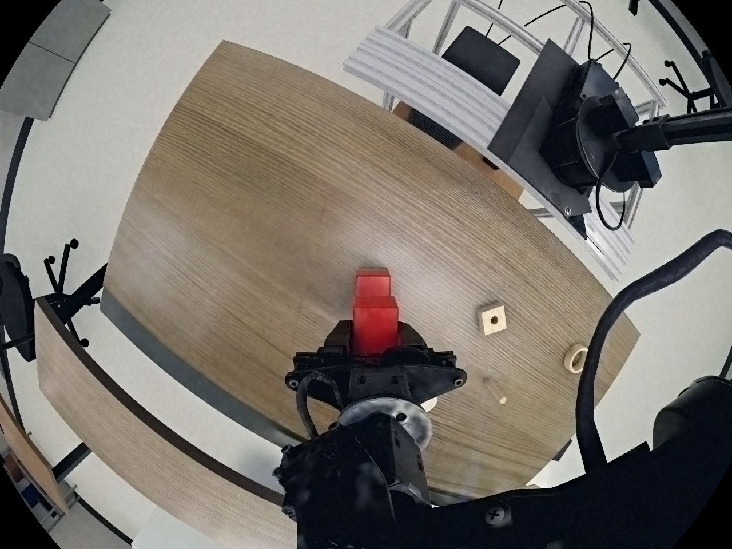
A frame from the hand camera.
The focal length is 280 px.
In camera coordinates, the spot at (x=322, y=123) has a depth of 11 inches.
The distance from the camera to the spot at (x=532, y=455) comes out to 14 inches.
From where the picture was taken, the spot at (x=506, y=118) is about 11 inches away.
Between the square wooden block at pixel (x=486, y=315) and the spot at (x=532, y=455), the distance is 12 inches.
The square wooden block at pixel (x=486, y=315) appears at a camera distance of 12 inches.
